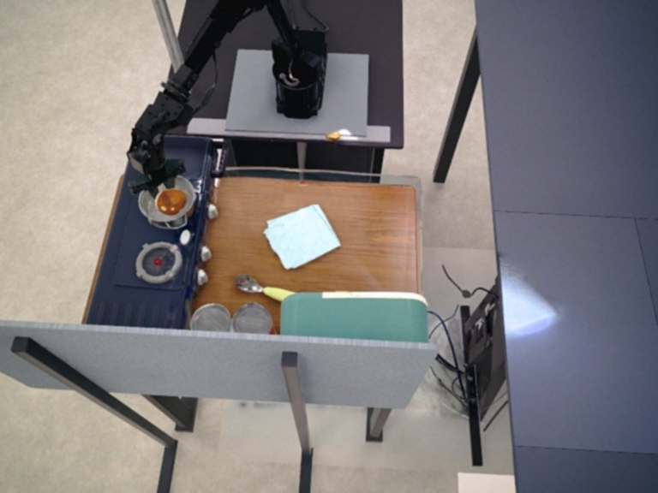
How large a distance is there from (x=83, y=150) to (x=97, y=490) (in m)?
1.13

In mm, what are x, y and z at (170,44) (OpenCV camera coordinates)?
(-317, -404, 1155)

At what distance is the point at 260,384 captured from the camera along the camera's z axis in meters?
0.97

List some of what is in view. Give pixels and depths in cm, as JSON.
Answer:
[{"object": "blue cloth", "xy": [299, 234], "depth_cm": 110.6}]

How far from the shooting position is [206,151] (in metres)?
1.15

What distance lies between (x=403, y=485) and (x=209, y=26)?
1233mm

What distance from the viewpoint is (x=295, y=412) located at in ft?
3.44

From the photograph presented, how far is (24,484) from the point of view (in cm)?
153.5

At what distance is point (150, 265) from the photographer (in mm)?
1024

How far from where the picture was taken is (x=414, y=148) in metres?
2.05

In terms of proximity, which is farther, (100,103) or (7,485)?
(100,103)

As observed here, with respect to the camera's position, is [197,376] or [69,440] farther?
[69,440]

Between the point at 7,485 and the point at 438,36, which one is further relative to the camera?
the point at 438,36

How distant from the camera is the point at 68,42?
2.27m

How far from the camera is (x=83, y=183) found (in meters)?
1.97

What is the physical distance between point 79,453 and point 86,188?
0.86m

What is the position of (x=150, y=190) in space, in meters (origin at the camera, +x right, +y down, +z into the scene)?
(-0.311, -0.098, 1.008)

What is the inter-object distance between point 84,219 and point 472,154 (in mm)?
1338
